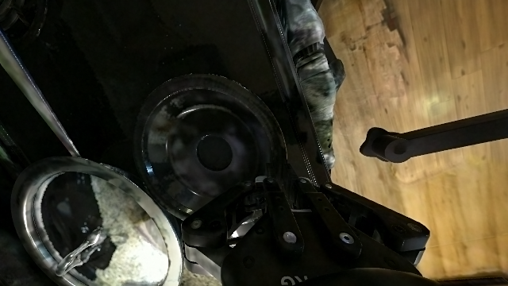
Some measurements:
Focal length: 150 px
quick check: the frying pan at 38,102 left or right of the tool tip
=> Should be left.
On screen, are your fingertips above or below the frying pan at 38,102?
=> In the shot, the fingertips are below the frying pan at 38,102.
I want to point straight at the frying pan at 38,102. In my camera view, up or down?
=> The gripper should go up.
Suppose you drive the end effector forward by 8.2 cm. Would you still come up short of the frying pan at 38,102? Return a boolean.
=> false
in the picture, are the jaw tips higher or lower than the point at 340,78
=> In the picture, the jaw tips appear lower than the point at 340,78.
